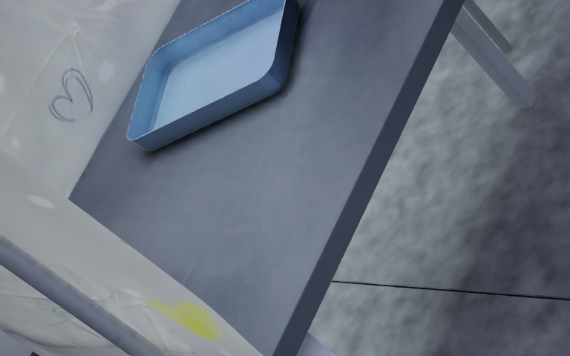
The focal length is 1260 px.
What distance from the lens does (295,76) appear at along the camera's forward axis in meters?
1.613

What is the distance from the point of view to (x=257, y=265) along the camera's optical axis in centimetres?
142.5

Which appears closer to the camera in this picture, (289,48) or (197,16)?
(289,48)

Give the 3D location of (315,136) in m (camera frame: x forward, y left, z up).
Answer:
(1.501, -0.037, 0.049)

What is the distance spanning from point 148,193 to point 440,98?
1115 millimetres

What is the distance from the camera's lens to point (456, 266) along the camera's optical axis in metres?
2.323

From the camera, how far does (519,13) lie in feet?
8.683

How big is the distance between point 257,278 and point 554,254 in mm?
919

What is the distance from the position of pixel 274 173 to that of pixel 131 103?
430 mm

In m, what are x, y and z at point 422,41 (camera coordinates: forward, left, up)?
(1.473, -0.161, 0.161)

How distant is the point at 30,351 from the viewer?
297.3 cm

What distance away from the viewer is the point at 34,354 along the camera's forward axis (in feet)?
9.723

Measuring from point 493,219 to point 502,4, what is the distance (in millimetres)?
592

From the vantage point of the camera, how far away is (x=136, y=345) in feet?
3.889

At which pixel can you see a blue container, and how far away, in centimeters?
(228, 70), 172.9 centimeters

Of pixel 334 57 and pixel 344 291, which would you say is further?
pixel 344 291

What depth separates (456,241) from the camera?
2363mm
